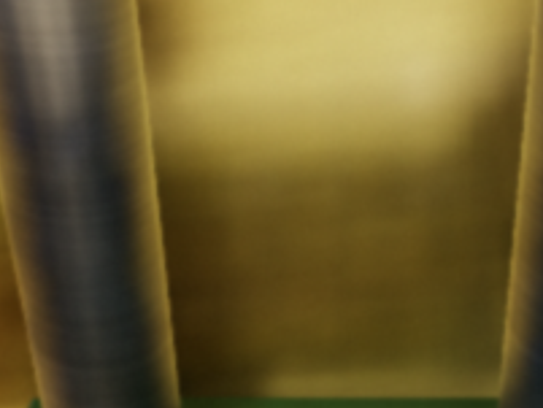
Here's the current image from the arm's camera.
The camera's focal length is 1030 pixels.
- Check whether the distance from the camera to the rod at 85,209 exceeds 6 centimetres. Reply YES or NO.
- YES
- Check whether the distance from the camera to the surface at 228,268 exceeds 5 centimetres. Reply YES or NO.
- YES
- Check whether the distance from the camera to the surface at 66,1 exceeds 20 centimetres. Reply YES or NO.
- NO
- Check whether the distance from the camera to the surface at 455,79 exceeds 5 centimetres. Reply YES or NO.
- YES
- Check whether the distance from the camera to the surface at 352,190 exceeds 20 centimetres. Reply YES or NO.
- NO
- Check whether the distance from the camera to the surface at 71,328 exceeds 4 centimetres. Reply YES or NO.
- YES
